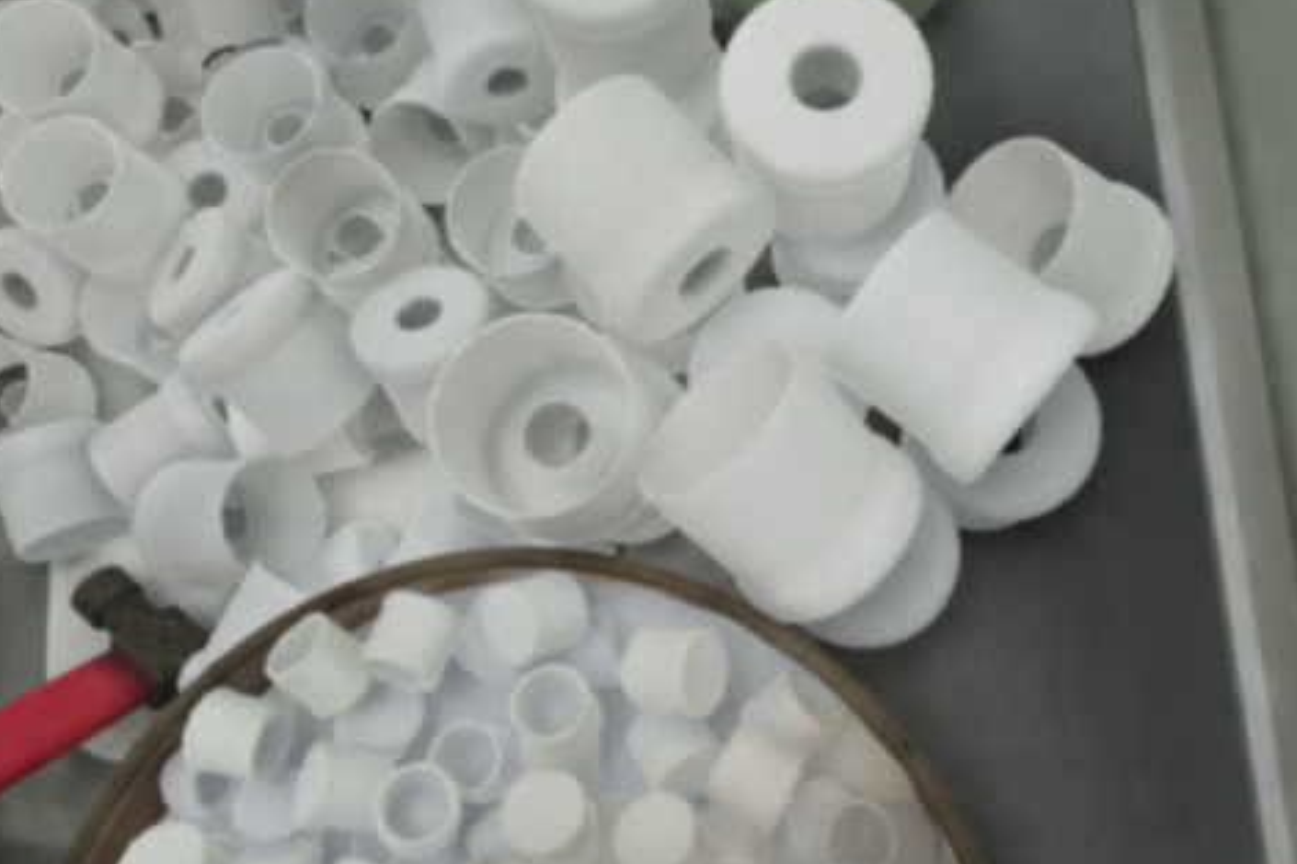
What's the actual width across the white cap at pixel (829, 512)?
A) 87 millimeters B) 30 millimeters C) 51 millimeters D) 146 millimeters
Answer: C) 51 millimeters
camera to the white cap at pixel (829, 512) distance pls
A) 164 millimeters B) 63 millimeters C) 265 millimeters D) 102 millimeters
Answer: C) 265 millimeters
